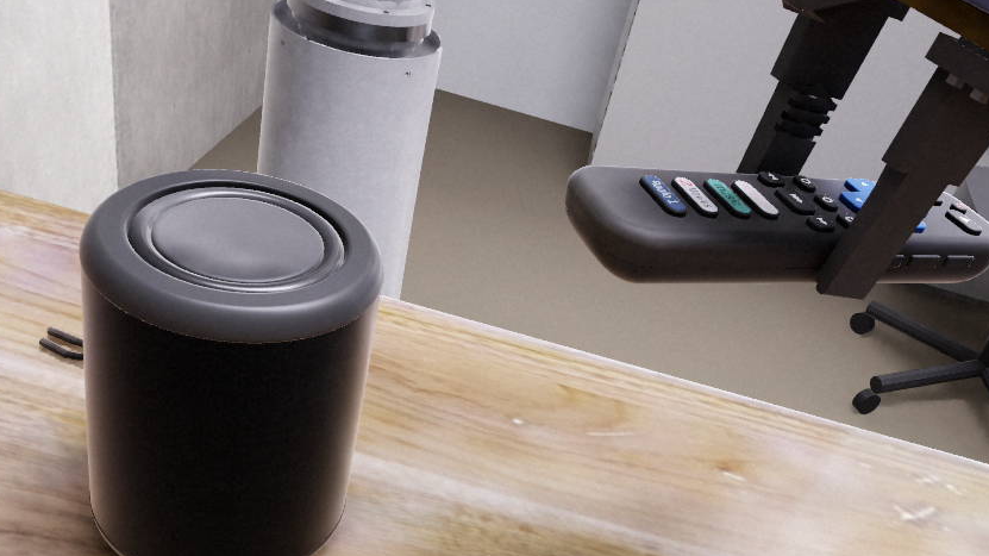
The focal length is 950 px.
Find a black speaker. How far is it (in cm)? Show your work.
Pixel: (249, 339)
Edge pixels: (84, 383), (367, 371)
Apparent size = sqrt((367 - 84)^2 + (383 - 371)^2) = 283 px
True size ≈ 7.5 cm
Distance from the camera = focal length * true size / apparent size = 950 * 7.5 / 283 = 25.2 cm
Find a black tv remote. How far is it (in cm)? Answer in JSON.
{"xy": [694, 217], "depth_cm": 24.3}
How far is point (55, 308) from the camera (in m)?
0.373
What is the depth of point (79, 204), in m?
1.789
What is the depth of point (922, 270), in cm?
27.5
